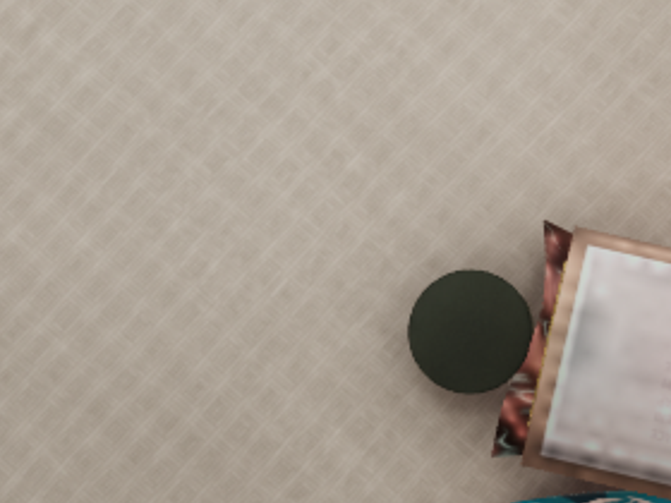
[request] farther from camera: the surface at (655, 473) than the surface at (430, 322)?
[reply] No.
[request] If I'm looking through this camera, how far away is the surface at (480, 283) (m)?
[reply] 0.185 m.
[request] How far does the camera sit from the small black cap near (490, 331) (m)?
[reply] 0.183 m.
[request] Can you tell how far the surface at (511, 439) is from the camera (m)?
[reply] 0.179 m.
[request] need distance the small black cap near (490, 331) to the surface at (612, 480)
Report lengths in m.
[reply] 0.046 m.
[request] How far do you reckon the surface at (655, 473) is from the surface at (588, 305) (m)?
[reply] 0.042 m.
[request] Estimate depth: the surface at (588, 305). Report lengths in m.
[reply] 0.170 m.
